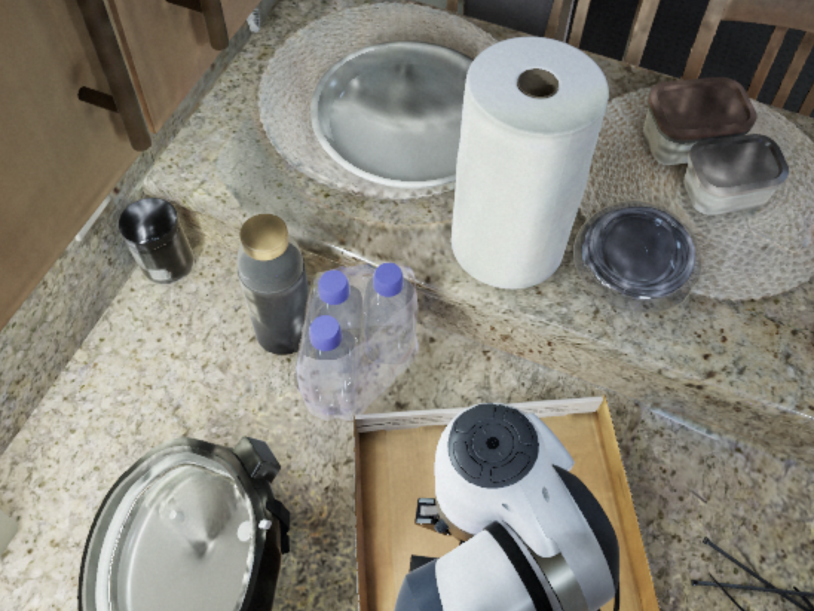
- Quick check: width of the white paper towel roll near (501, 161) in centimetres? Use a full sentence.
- Edge to edge, the white paper towel roll near (501, 161) spans 14.8 centimetres.
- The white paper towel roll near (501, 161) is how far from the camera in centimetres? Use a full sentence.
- The camera is separated from the white paper towel roll near (501, 161) by 87.9 centimetres.
